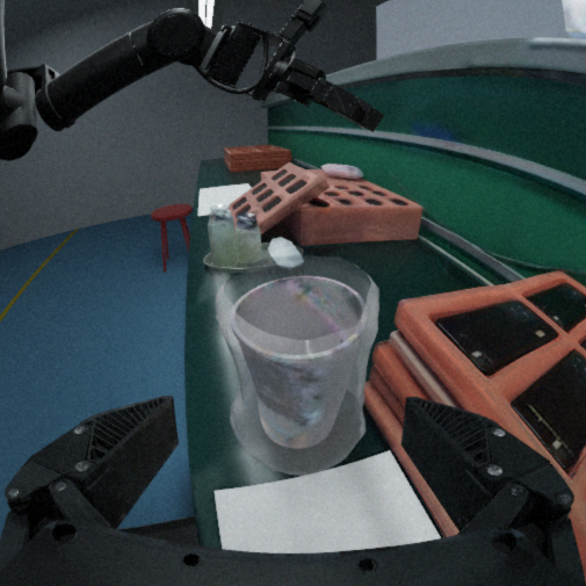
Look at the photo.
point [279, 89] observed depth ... 12.1 inches.
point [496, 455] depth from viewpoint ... 2.5 inches.
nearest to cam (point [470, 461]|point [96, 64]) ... Point [470, 461].
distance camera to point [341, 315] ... 9.9 inches.
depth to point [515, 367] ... 7.4 inches.
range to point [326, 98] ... 10.7 inches.
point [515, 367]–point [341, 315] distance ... 6.4 inches.
